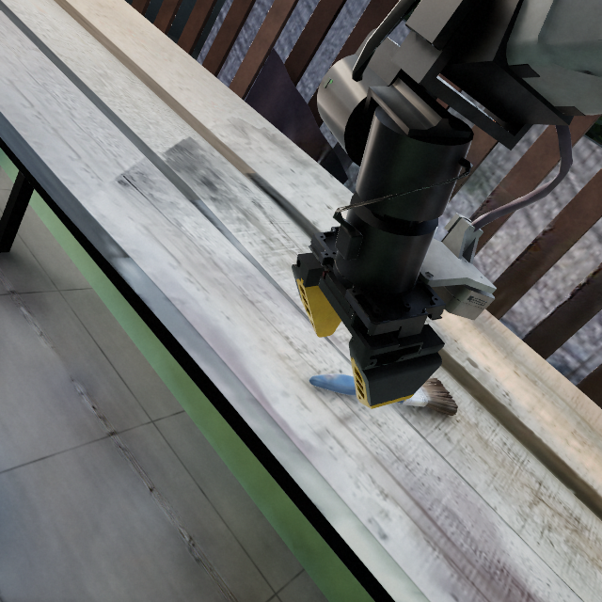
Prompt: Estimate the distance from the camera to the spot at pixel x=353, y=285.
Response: I'd say 34.9 cm.

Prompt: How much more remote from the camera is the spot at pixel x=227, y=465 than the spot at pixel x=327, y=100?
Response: Just about 74.3 cm.

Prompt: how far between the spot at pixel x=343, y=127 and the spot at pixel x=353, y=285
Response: Just about 10.0 cm.

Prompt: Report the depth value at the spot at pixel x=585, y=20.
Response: It's 21.6 cm away.

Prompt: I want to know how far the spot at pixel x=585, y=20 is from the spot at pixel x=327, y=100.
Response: Approximately 17.5 cm.

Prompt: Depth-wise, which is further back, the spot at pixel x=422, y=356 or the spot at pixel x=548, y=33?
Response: The spot at pixel x=422, y=356 sits farther back.

